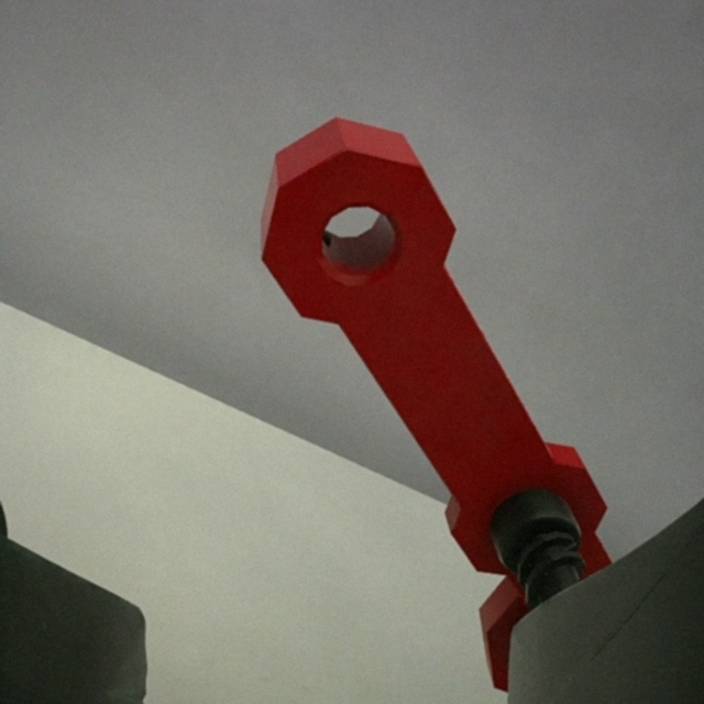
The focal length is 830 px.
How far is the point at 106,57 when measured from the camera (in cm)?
46.3

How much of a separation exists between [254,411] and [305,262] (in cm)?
44.7

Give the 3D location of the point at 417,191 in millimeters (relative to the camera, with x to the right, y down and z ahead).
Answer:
(10, -25, 128)

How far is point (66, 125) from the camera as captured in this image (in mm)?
478

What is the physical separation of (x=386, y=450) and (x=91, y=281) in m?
0.233

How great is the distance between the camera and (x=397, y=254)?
0.437 ft

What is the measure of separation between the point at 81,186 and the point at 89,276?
0.188 feet

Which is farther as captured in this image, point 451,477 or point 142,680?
point 451,477

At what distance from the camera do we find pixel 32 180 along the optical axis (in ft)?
1.608

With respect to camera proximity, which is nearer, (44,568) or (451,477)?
(44,568)

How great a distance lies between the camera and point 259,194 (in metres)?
0.504

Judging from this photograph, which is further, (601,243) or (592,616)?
(601,243)

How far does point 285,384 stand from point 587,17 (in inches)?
11.55

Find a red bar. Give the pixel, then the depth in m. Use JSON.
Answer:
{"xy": [409, 342], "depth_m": 0.141}

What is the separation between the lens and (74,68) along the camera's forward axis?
18.28 inches

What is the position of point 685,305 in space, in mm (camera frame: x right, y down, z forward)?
(226, -32, 561)

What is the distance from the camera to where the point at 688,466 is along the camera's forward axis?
62.2 centimetres

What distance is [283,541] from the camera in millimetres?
449
